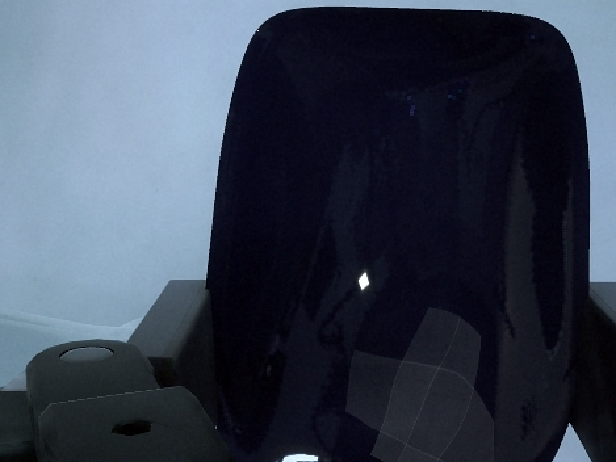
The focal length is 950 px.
The surface at (x=67, y=109) is at a depth of 13.5in.
The segment joining the surface at (x=423, y=318) and the surface at (x=96, y=294) has a length of 8.0in.
The distance from the camera to the surface at (x=423, y=318) is 5.8in.
The camera sees the surface at (x=96, y=294) at a depth of 12.9in.
The surface at (x=62, y=156) sits 13.4in from the camera.
